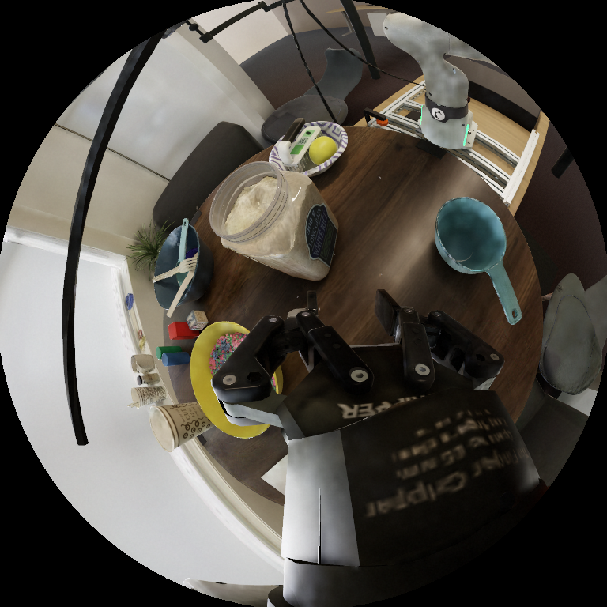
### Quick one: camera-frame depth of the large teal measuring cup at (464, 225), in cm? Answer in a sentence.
Looking through the camera, the large teal measuring cup at (464, 225) is about 21.4 cm away.

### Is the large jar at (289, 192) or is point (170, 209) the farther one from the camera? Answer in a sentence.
Comparing the large jar at (289, 192) with point (170, 209), the object at greater depth is point (170, 209).

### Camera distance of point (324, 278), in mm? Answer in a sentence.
The distance from the camera to point (324, 278) is 300 mm.

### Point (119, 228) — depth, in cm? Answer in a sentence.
The estimated depth of point (119, 228) from the camera is 116.7 cm.

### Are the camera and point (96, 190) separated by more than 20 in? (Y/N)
Y.

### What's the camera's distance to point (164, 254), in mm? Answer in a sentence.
The estimated depth of point (164, 254) from the camera is 403 mm.

